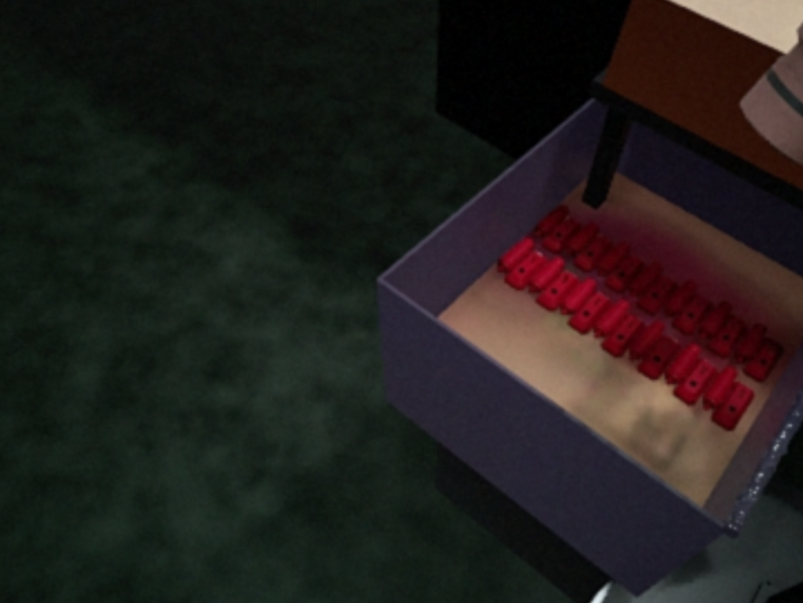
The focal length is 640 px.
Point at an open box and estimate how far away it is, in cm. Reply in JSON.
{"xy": [576, 436], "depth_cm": 81.0}
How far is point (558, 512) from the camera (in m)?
1.00
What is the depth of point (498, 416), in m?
0.92
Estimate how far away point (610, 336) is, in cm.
110.5
